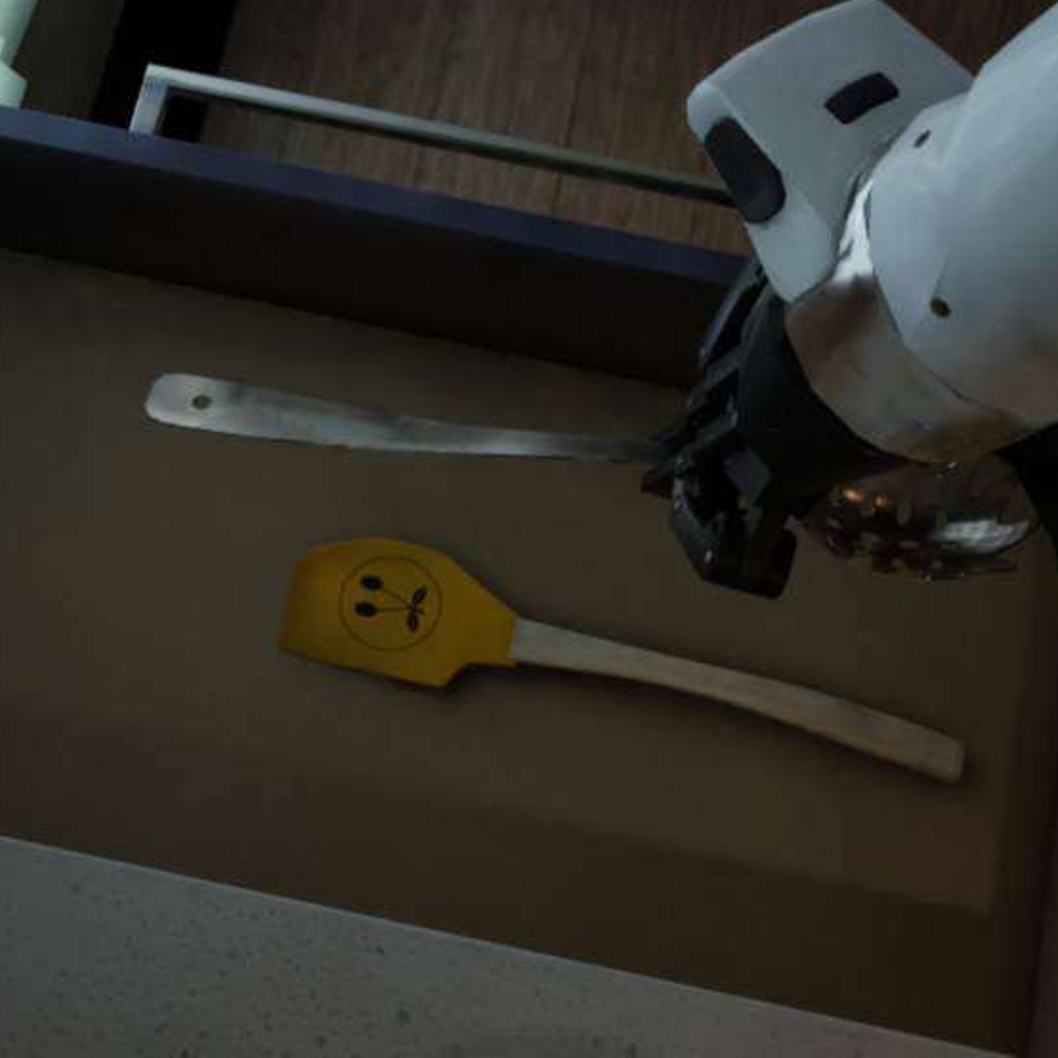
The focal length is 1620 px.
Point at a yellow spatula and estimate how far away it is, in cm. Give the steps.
Position in the image: (369, 627)
Endpoints: (290, 585), (937, 731)
Span in the image = sqrt((937 - 290)**2 + (731 - 585)**2) = 663 px
Real span ~ 30.4 cm
Distance from the camera = focal length * real span / span in the image = 1620 * 30.4 / 663 = 74.3 cm
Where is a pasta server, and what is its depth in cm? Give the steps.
Position in the image: (233, 409)
Endpoints: (149, 396), (608, 462)
Span in the image = sqrt((608 - 149)**2 + (462 - 396)**2) = 464 px
Real span ~ 19.2 cm
Distance from the camera = focal length * real span / span in the image = 1620 * 19.2 / 464 = 67.0 cm
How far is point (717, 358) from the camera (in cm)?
58.6
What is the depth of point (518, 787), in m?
0.74
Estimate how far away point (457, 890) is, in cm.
72.9
